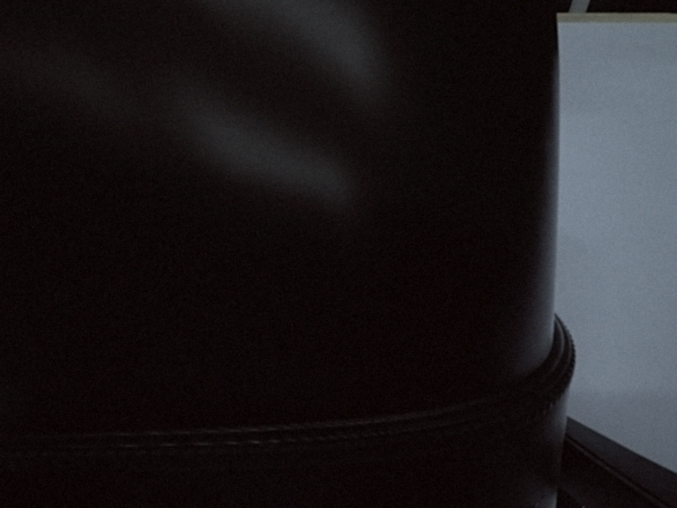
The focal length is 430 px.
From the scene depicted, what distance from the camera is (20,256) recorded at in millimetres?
38

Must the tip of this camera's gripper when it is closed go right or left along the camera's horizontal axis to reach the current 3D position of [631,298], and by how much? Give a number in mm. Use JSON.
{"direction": "right", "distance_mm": 98}

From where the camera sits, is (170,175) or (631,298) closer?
(170,175)

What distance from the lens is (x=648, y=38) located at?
32.6cm

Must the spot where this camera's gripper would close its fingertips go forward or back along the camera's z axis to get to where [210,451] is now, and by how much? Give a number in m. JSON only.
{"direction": "back", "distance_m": 0.050}

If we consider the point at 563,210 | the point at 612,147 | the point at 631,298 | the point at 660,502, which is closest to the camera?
the point at 660,502

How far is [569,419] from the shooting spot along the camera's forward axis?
81 millimetres

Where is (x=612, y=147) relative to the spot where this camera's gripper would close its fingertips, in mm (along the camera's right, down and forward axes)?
(136, -91, 121)

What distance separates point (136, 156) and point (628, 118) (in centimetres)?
27.3

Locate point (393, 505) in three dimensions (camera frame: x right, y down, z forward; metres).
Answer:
(0.006, 0.026, 0.045)

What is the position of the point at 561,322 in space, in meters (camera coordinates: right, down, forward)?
(0.036, 0.011, 0.069)

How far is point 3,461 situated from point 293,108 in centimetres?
4.6

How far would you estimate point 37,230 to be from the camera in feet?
0.122

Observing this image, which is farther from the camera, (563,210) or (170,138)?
(563,210)

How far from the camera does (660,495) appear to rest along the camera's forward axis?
5.6 centimetres

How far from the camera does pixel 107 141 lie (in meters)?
0.036

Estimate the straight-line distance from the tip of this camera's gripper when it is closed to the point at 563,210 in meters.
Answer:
0.139

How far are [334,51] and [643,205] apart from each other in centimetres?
19.1

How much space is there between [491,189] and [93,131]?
38mm

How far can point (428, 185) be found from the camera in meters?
0.043

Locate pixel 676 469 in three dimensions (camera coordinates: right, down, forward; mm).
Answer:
(83, 53, 106)

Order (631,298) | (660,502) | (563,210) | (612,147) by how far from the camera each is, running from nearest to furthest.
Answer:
(660,502), (631,298), (563,210), (612,147)

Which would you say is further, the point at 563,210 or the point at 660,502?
the point at 563,210

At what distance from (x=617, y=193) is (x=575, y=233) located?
0.038 meters

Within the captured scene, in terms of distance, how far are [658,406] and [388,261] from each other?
11.9 cm

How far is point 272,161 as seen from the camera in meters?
0.039

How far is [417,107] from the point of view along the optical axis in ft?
0.138
